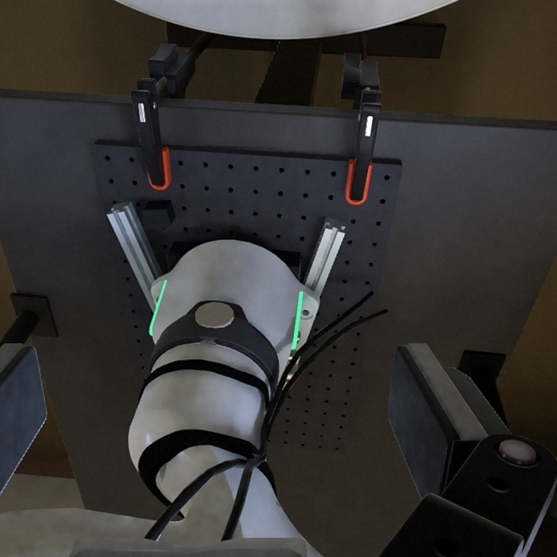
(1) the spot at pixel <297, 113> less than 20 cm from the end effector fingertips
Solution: No
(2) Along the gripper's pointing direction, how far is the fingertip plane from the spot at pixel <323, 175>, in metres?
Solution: 0.40 m more.
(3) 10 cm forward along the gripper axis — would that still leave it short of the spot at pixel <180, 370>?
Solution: Yes
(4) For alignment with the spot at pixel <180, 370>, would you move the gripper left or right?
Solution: left
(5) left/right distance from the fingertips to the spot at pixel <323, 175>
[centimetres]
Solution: 8 cm to the right.
